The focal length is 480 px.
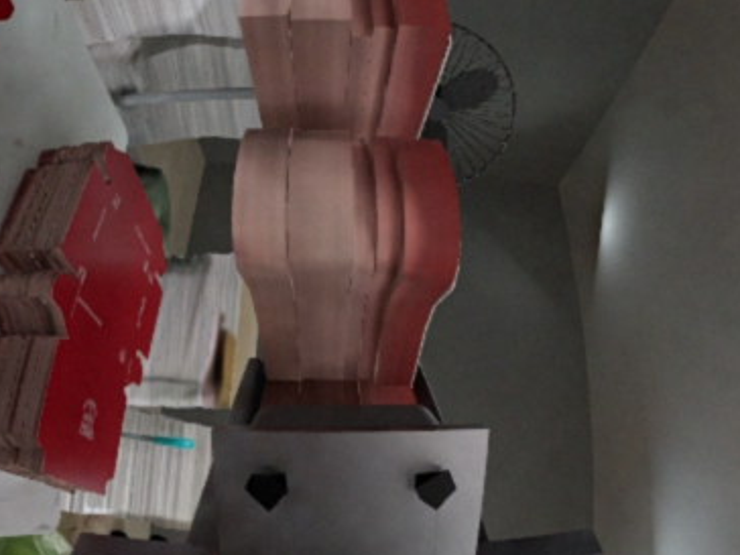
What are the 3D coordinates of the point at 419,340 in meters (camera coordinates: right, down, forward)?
(0.012, 0.015, 0.113)

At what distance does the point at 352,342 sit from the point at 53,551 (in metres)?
1.055

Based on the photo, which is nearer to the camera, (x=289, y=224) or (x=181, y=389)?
(x=289, y=224)

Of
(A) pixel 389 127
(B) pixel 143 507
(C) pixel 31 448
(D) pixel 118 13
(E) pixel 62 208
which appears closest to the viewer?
(A) pixel 389 127

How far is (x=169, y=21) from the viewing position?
3.094 feet

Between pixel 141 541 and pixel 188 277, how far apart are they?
1.225m

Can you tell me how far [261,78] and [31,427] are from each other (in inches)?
15.53

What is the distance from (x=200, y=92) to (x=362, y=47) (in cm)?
135.2

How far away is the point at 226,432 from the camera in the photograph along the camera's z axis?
0.138 ft

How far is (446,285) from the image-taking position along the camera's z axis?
0.289 ft

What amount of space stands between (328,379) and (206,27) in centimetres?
111.2

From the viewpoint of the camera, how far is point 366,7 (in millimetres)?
87

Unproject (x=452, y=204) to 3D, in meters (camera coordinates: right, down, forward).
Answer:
(0.014, -0.013, 0.082)

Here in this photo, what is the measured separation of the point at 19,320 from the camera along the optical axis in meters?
0.382

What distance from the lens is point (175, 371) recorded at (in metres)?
1.158

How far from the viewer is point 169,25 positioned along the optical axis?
3.134 ft

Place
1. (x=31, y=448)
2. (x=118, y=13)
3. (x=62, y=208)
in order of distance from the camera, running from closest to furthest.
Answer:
(x=31, y=448) < (x=62, y=208) < (x=118, y=13)

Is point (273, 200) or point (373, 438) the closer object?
point (373, 438)

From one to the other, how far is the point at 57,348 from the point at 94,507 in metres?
0.959

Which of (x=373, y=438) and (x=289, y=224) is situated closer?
(x=373, y=438)

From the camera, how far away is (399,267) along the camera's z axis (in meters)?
0.087

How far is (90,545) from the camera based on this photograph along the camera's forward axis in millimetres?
64

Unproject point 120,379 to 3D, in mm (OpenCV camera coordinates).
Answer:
(-299, 117, 514)
